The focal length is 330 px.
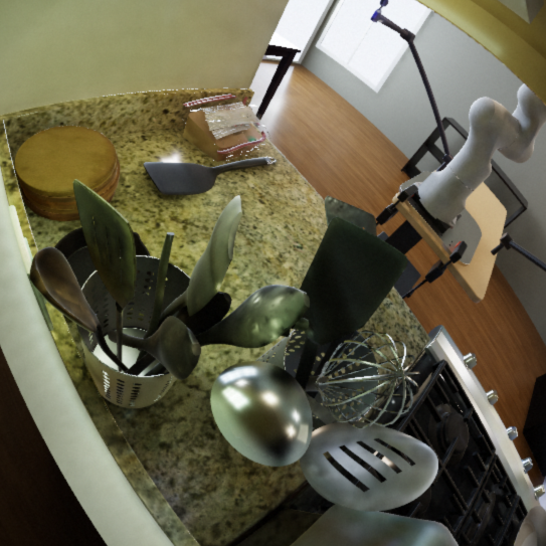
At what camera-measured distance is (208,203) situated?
62.6cm

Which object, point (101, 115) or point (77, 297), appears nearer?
point (77, 297)

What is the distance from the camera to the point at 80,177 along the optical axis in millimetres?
433

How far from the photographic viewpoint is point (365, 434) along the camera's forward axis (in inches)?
10.18

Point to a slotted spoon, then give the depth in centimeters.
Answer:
(336,485), 20.2 centimeters

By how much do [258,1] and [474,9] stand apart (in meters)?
0.568

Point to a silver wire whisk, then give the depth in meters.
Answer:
(323,380), 0.355 meters

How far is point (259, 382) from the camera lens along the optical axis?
210 millimetres

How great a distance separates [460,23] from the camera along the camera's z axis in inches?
7.11

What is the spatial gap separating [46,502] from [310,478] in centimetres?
122.0

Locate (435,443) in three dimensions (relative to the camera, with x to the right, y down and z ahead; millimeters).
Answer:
(327, 330, 542)

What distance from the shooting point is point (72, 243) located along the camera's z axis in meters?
0.439

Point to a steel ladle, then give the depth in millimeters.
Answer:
(250, 420), 189 millimeters

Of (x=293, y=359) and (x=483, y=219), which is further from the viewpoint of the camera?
(x=483, y=219)

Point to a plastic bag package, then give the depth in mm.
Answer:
(235, 122), 700 mm

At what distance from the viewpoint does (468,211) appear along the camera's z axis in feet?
3.791

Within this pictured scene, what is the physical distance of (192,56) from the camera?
58.9 cm

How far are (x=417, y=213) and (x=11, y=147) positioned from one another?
3.395 ft

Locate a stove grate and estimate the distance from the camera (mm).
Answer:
[414, 427], 499 mm

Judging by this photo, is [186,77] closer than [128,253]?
No

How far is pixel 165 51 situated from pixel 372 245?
0.573 metres

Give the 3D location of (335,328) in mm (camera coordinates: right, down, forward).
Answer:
(62, 54, 322)
